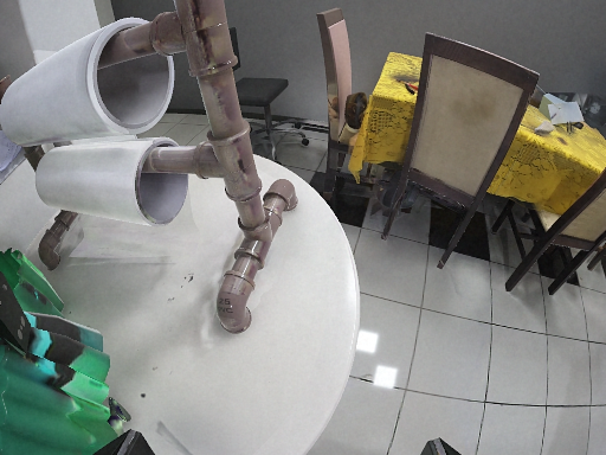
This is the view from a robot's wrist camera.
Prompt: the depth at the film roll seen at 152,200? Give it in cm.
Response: around 30.1 cm

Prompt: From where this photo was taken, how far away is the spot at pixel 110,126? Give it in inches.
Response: around 6.3 in

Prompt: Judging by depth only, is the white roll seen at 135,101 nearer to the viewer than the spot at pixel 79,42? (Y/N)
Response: N

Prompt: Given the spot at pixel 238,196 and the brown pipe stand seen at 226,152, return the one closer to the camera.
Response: the brown pipe stand seen at 226,152

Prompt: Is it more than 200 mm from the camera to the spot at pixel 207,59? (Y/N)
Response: N

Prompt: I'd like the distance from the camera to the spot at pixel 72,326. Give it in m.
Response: around 0.157 m

